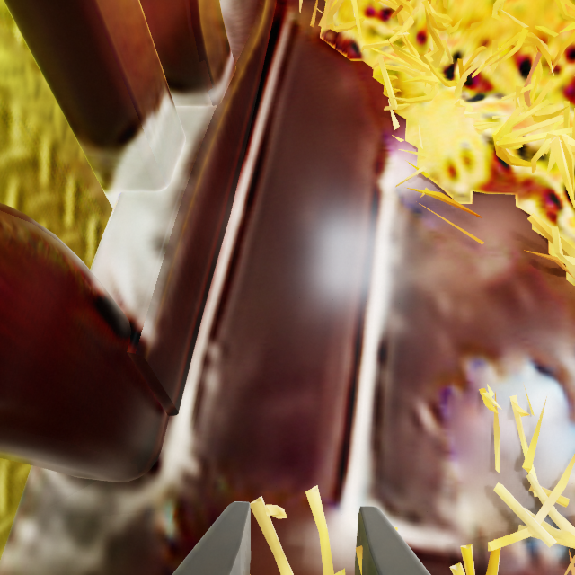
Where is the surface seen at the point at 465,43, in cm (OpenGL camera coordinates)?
(5.6, 7.6, -21.6)

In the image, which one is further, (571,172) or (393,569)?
(571,172)

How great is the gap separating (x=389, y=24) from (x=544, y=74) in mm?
55

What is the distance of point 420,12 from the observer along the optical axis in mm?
225

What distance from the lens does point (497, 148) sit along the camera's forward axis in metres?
0.198

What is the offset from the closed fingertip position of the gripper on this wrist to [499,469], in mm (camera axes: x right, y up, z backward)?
(45, -1, -43)

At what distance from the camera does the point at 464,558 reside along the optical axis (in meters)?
0.141

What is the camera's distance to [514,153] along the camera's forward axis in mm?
200

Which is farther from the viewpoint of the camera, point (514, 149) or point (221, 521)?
point (514, 149)

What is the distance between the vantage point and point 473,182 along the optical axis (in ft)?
0.650

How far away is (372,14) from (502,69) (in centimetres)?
4.9

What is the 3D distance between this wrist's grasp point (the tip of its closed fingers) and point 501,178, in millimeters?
126

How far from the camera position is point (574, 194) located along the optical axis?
0.621 ft

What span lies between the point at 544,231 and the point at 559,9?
0.067 metres

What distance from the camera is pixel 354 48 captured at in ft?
0.765

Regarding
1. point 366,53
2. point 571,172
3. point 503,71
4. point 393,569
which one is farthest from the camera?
point 366,53

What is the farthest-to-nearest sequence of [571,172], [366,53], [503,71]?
[366,53] > [503,71] > [571,172]

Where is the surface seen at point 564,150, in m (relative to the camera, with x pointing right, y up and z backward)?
(0.074, 0.036, -0.184)

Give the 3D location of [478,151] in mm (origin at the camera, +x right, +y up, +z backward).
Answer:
(56, 40, -202)

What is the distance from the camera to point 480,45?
0.692 feet

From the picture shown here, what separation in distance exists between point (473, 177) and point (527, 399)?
0.222 ft

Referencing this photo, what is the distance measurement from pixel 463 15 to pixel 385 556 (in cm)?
17.9

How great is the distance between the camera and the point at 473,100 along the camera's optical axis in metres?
0.213

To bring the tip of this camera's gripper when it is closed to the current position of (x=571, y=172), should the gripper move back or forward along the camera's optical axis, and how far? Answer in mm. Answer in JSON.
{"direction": "forward", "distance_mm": 72}

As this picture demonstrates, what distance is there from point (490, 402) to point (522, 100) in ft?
0.330

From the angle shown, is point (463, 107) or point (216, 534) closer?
point (216, 534)
